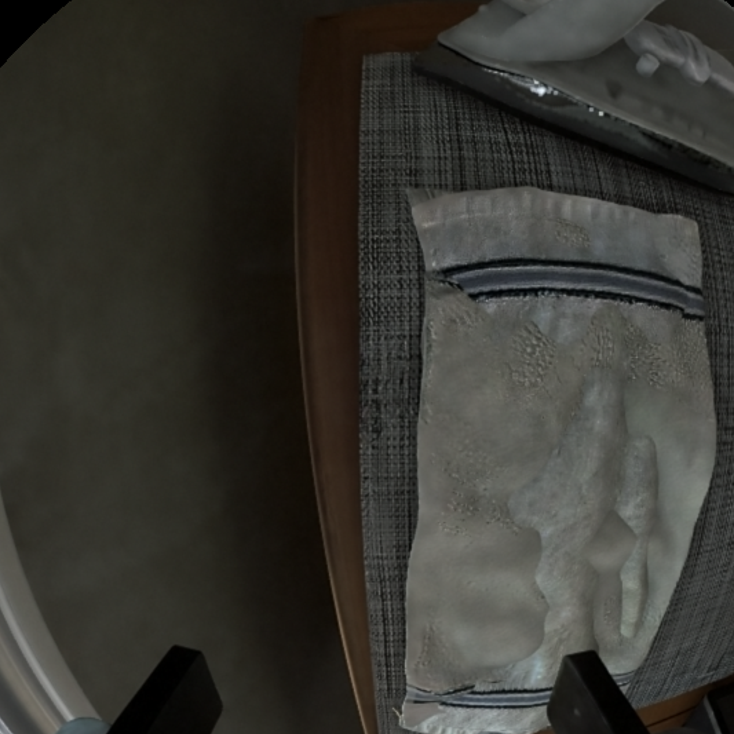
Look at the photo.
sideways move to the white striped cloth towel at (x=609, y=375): Right 3.8 inches
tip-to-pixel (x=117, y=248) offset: Left 5.0 inches, then up 5.1 inches, then forward 2.6 inches
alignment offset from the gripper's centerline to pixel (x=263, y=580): Left 4.0 inches, then down 3.6 inches
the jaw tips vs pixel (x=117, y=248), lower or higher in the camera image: Lower
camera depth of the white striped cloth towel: 5.6 inches
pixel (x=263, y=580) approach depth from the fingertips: 6.9 inches
